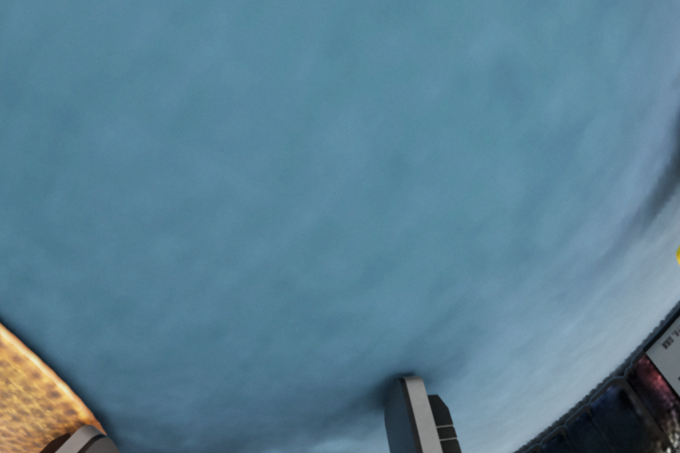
- Which way should the end effector shift to line up with the surface at x=562, y=385, left or right?
[A] right [B] left
- A
- What forward advance puts the fingertips level with the surface at x=562, y=385 (centimetres)? A rough figure will do.
- 1cm
- How far is it, along the gripper's heading, from the fingertips to the surface at x=616, y=372?
[A] 4cm [B] 2cm
- B
- Determine how far the end effector tips are from the surface at x=529, y=436.
[A] 17cm [B] 11cm
- A
- Should the end effector go left or right so it's aligned with the surface at x=616, y=372?
[A] left [B] right
- B
